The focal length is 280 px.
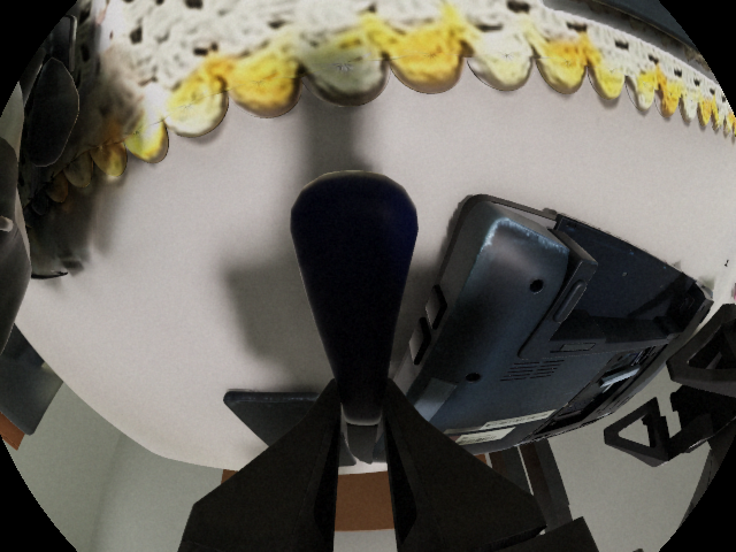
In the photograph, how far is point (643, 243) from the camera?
0.360 ft

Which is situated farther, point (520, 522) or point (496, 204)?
point (496, 204)

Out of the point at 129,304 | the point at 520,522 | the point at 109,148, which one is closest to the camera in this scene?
the point at 520,522

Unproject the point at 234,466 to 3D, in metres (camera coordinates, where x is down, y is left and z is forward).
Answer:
(0.279, 0.196, 0.304)

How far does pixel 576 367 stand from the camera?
0.380 ft

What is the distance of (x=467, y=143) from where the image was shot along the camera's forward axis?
8.4 cm

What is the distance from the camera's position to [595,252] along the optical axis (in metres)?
0.097

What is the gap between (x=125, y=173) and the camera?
3.08 inches

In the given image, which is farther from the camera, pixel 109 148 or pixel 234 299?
pixel 234 299

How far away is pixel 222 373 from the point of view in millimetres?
155

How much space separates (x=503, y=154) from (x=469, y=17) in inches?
2.00

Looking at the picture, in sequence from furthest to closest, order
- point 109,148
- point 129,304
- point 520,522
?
1. point 129,304
2. point 109,148
3. point 520,522

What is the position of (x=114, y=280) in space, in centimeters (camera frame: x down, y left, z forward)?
(0.2, 14.2, 10.9)

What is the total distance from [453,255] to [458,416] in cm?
9.2

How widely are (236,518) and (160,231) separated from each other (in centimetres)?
11.3

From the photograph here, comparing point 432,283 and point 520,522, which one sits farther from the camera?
point 432,283

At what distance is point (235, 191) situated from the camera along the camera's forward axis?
90mm

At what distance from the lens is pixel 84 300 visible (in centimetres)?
11.6

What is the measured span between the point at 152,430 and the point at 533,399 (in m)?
0.422

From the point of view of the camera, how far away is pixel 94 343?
5.58 inches

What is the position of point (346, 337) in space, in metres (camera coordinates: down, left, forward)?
(0.015, 0.005, 0.068)

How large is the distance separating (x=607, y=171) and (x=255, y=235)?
6.23 inches
